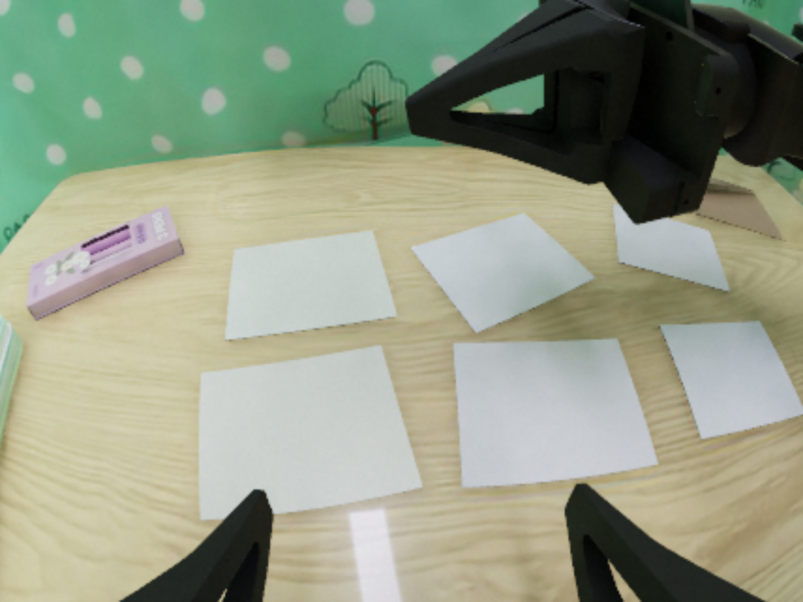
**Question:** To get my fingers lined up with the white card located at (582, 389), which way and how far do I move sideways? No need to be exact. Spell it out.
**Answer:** ten centimetres right

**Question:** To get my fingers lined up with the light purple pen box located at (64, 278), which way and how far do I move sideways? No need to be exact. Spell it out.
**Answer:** twenty-seven centimetres left

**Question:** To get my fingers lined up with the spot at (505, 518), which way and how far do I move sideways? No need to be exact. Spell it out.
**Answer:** four centimetres right

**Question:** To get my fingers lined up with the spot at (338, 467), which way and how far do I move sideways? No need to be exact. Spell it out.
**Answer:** four centimetres left

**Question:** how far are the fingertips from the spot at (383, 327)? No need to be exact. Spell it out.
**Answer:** sixteen centimetres

